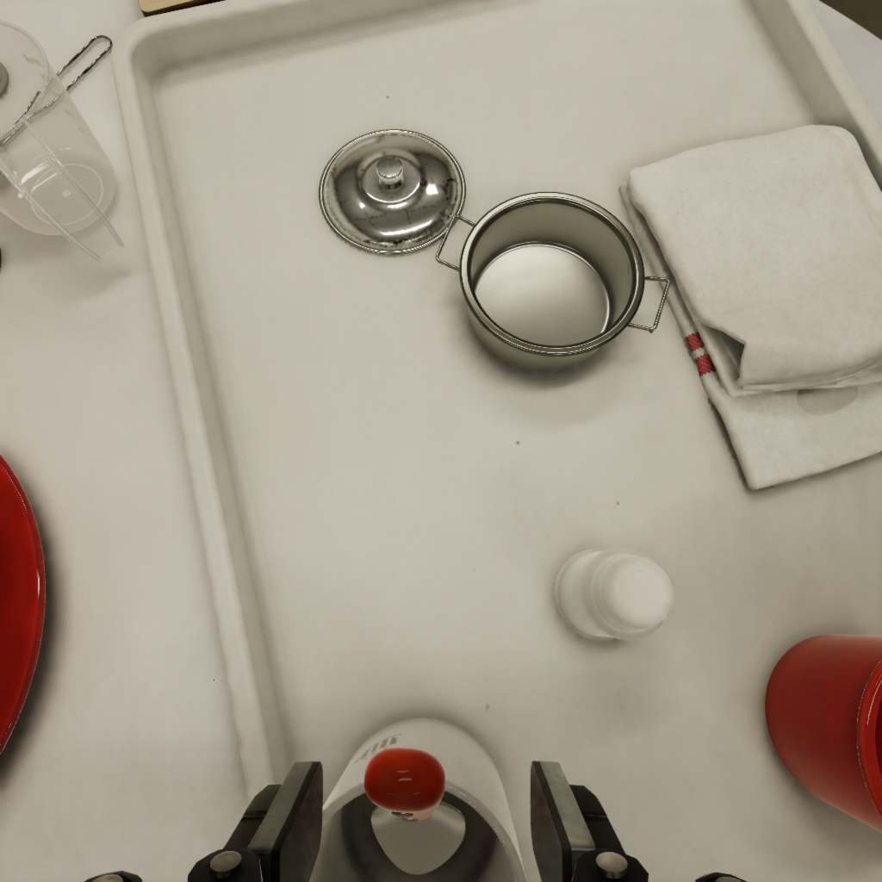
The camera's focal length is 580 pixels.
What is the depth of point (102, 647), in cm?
30.2
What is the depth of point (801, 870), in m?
0.272
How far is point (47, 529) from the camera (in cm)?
31.8
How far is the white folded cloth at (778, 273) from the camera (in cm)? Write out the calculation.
True size: about 20.6 cm
Edges: (732, 140), (844, 464)
Size in pixels = sqrt((844 - 732)^2 + (464 - 140)^2) = 343 px
Distance = focal length * true size / size in pixels = 580 * 20.6 / 343 = 34.8 cm
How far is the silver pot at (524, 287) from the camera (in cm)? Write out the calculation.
True size: about 10.0 cm
Edges: (467, 309), (634, 240)
Size in pixels = sqrt((634 - 467)^2 + (309 - 240)^2) = 181 px
Distance = focal length * true size / size in pixels = 580 * 10.0 / 181 = 32.0 cm
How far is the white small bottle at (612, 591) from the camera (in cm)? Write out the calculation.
True size: about 3.9 cm
Edges: (612, 547), (612, 638)
Size in pixels = 638 - 547 = 91 px
Distance = focal length * true size / size in pixels = 580 * 3.9 / 91 = 24.9 cm
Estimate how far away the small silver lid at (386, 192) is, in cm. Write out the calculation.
True size: about 9.3 cm
Edges: (318, 192), (465, 192)
Size in pixels = 465 - 318 = 147 px
Distance = focal length * true size / size in pixels = 580 * 9.3 / 147 = 36.7 cm
